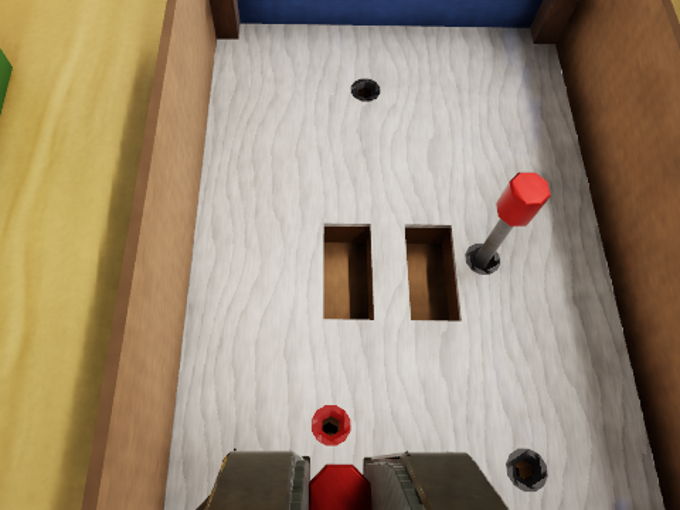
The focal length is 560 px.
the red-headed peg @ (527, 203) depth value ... 13 cm.
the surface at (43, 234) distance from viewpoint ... 18 cm.
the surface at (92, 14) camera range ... 22 cm.
